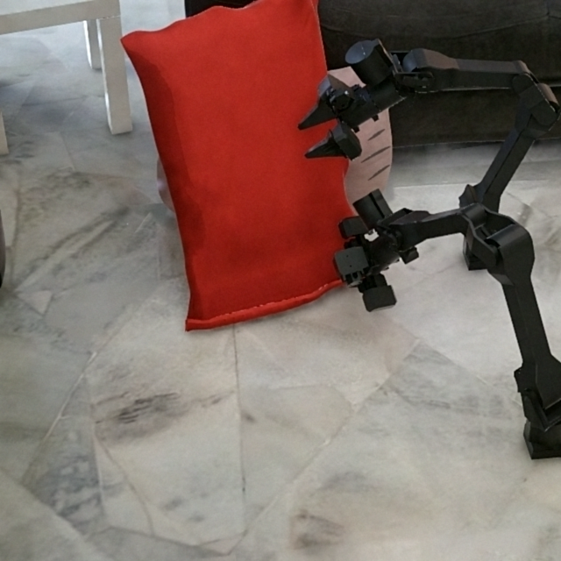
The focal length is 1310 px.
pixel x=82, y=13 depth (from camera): 9.1 ft
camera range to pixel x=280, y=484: 7.3 ft
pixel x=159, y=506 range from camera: 7.2 ft
